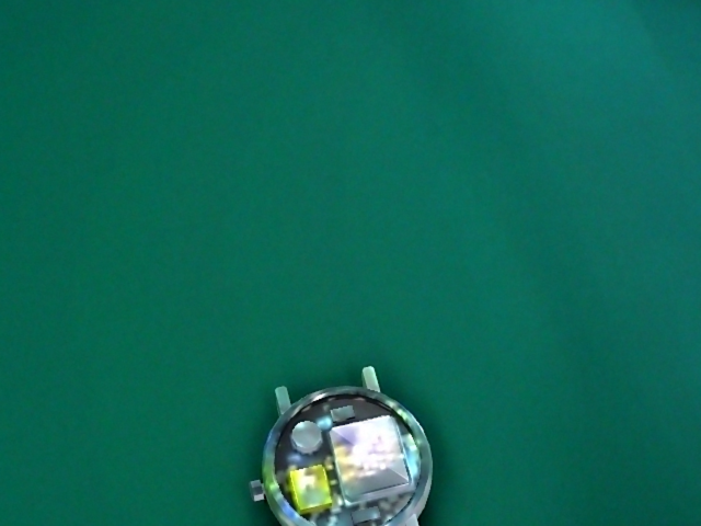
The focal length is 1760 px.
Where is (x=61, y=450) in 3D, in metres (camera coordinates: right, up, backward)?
(-0.064, -0.042, -0.392)

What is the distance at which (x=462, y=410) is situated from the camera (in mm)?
399

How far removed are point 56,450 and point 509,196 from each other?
0.404 feet

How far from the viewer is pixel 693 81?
1.447 ft

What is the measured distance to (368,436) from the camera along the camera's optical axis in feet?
1.259

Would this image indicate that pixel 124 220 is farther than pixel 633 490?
Yes

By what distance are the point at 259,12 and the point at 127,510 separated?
0.135m

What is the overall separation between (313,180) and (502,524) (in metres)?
0.096

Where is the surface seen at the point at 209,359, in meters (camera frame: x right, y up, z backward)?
(-0.032, -0.022, -0.403)

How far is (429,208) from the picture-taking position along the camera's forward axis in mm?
423

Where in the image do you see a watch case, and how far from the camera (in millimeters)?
(385, 455), 382 millimeters

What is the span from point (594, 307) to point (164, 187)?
0.106 meters

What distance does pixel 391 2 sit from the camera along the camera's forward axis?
450mm

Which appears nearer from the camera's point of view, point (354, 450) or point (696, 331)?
point (354, 450)

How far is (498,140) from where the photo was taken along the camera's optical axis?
43.2 cm

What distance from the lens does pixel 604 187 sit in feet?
1.399

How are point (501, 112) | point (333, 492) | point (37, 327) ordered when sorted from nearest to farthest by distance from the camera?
point (333, 492)
point (37, 327)
point (501, 112)

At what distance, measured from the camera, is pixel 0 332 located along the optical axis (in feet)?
1.329
